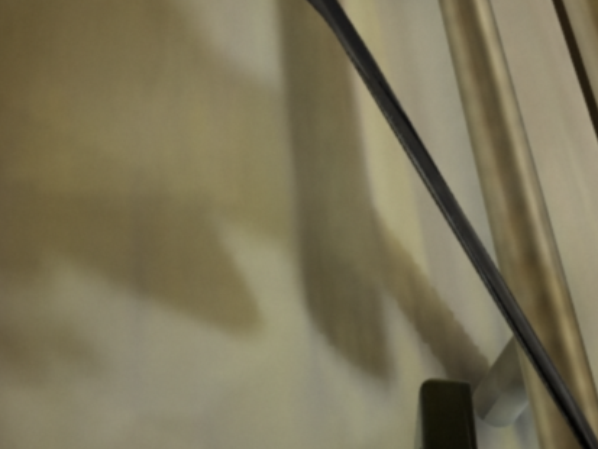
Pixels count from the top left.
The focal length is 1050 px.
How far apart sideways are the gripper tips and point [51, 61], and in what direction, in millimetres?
105 mm to the left
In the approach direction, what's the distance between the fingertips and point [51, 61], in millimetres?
74 mm
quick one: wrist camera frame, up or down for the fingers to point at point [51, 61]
Up
